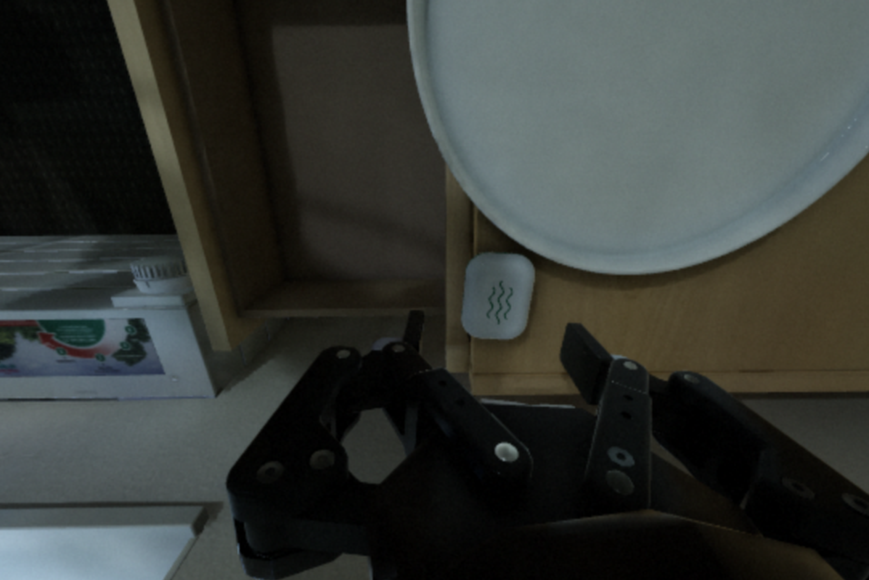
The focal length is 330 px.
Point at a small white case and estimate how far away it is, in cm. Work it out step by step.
Pixel: (498, 296)
Edges: (493, 338), (502, 252)
Apparent size = √((502 − 493)² + (338 − 252)²) = 86 px
Real size ≈ 5.7 cm
Distance from the camera = focal length × real size ÷ apparent size = 330 × 5.7 ÷ 86 = 21.9 cm
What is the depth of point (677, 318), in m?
0.24
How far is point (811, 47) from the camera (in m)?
0.17
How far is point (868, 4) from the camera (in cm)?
16.4
